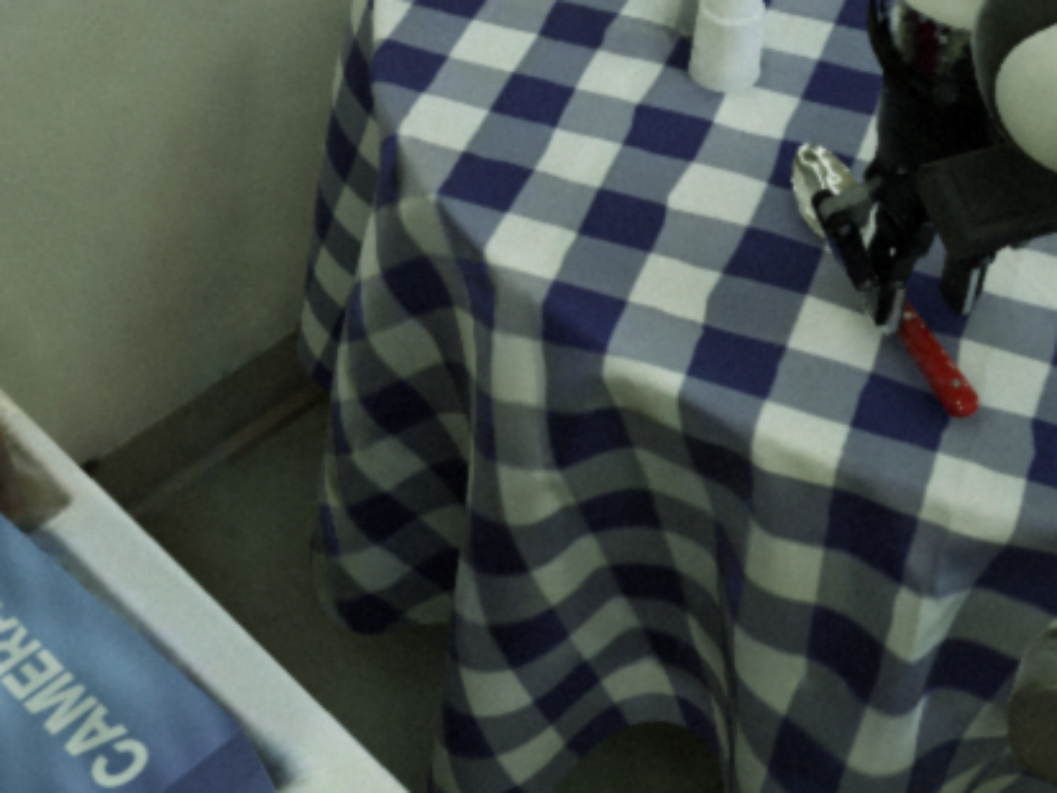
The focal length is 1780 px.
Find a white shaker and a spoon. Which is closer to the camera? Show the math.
White shaker: pixel (725, 47), depth ≈ 107.9 cm
Spoon: pixel (937, 359), depth ≈ 92.1 cm
Depths: 92.1 < 107.9
Closer: spoon
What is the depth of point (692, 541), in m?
1.045
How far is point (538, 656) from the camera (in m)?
1.134
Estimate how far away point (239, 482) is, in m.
1.824
